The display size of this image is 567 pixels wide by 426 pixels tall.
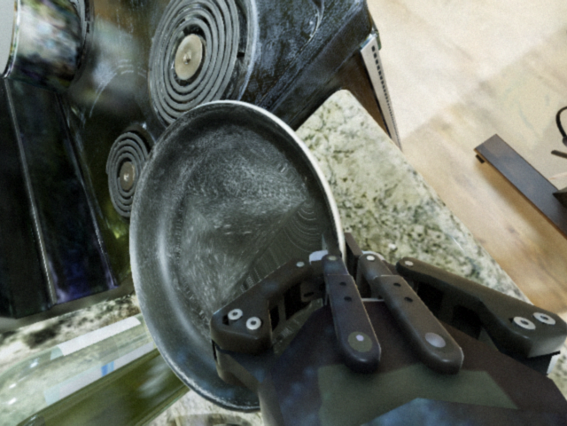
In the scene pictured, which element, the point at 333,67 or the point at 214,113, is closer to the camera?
the point at 214,113

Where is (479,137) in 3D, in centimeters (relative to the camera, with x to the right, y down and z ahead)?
(80.6, -30.9, 88.1)

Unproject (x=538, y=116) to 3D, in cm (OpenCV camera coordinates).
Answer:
(94.7, -35.6, 79.4)

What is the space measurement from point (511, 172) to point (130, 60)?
1.146m

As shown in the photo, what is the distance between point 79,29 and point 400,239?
2.465 feet

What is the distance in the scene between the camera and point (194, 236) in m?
0.273

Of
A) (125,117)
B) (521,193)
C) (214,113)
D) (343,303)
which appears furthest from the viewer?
(521,193)

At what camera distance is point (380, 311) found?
86 mm

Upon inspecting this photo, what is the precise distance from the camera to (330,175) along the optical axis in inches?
10.42

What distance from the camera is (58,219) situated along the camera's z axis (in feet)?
1.423

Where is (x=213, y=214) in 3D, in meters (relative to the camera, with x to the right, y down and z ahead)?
(-0.081, 0.002, 0.255)

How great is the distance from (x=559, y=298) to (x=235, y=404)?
1.208 m

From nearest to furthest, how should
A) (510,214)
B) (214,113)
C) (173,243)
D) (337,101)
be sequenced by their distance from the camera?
(214,113) < (337,101) < (173,243) < (510,214)

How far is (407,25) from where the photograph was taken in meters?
1.007

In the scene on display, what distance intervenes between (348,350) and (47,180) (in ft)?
2.137

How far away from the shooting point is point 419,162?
3.258 feet

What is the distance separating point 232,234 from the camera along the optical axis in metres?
0.238

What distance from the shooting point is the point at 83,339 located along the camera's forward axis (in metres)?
0.299

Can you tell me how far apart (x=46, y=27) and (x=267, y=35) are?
0.520 metres

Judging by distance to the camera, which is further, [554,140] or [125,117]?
[554,140]

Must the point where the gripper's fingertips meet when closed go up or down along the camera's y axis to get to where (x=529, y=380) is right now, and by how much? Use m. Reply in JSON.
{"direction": "down", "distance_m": 0.024}

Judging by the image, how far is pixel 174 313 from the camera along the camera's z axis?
275 mm

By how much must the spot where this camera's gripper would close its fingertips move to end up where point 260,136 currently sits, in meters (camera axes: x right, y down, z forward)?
(-0.063, -0.097, 0.044)

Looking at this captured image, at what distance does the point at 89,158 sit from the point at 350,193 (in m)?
0.583

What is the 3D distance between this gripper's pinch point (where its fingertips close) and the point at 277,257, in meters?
0.064

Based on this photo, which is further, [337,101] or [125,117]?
[125,117]

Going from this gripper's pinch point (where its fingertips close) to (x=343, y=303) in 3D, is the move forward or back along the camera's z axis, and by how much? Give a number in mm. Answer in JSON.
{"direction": "back", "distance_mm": 86}
